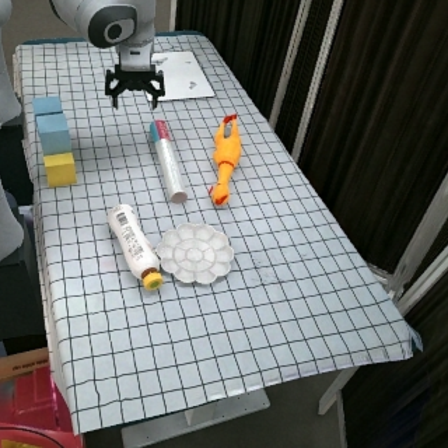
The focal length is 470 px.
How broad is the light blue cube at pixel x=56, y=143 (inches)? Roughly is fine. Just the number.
3
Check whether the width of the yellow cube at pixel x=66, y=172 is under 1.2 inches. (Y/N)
N
